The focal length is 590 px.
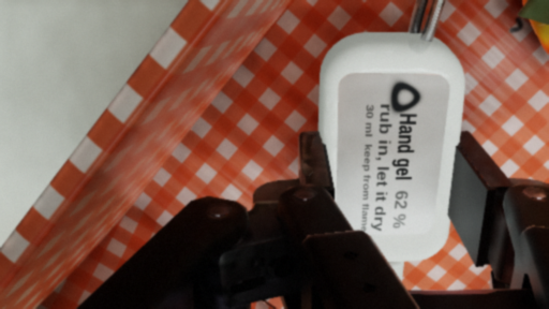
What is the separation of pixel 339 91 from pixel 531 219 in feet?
0.18

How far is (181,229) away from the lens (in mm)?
115

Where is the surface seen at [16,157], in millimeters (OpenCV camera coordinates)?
(-86, 1, 197)

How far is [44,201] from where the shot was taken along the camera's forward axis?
0.301 feet

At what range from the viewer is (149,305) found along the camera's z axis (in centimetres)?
9.4

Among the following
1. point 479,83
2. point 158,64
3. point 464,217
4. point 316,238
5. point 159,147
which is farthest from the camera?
point 479,83

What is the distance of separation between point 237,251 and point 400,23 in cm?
8.8

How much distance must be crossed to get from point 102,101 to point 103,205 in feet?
0.26

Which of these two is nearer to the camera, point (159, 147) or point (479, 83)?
point (159, 147)

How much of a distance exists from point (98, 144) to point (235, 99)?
0.09m

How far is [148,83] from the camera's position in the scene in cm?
8.4

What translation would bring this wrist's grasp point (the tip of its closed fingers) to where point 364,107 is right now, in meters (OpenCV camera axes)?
(-0.008, -0.014, -0.022)

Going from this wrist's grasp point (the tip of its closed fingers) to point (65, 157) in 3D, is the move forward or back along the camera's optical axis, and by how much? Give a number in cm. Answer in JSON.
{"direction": "forward", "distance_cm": 2.4}

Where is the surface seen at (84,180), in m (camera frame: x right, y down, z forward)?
(-0.029, 0.004, 0.090)

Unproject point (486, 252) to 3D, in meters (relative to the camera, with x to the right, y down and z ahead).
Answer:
(0.051, 0.024, 0.141)

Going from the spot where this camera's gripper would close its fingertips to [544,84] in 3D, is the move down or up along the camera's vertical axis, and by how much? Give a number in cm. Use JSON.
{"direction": "up", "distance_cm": 2.3}

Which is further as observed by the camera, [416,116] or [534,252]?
[416,116]

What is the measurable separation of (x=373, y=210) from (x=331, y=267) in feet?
0.23

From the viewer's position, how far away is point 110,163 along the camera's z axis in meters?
0.09

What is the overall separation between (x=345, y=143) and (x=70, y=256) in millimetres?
73

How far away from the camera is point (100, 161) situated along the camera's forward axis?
0.09m

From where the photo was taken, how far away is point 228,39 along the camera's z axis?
9.7 centimetres

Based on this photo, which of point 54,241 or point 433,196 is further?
point 433,196

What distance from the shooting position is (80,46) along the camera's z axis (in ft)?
0.60

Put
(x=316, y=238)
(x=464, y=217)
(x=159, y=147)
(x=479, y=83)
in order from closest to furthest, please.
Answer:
(x=316, y=238) < (x=159, y=147) < (x=464, y=217) < (x=479, y=83)

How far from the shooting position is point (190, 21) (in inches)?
3.16

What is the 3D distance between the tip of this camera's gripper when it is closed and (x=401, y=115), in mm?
24
